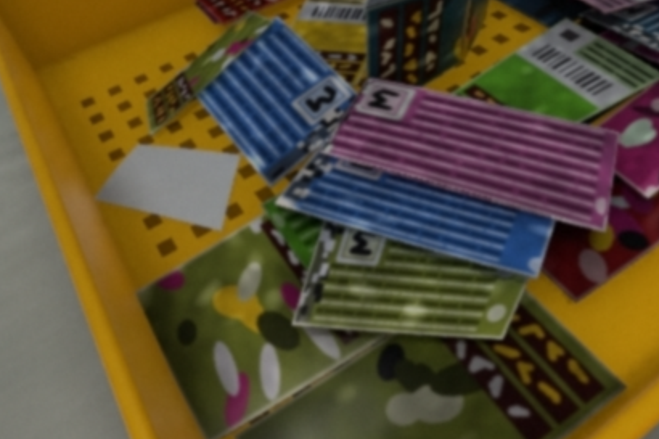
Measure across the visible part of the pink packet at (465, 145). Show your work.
Actual size ≈ 4.9 cm
Opposite edges: (344, 115), (612, 182)
Size in pixels = √((612 - 344)² + (182 - 115)²) = 276 px
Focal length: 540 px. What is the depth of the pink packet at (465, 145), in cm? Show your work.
Distance = focal length × actual size / size in pixels = 540 × 4.9 / 276 = 9.6 cm
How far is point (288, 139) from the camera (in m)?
0.12
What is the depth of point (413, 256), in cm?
8.9
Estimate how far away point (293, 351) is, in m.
0.09
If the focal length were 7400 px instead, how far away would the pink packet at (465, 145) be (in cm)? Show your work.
Distance = focal length × actual size / size in pixels = 7400 × 4.9 / 276 = 131.4 cm
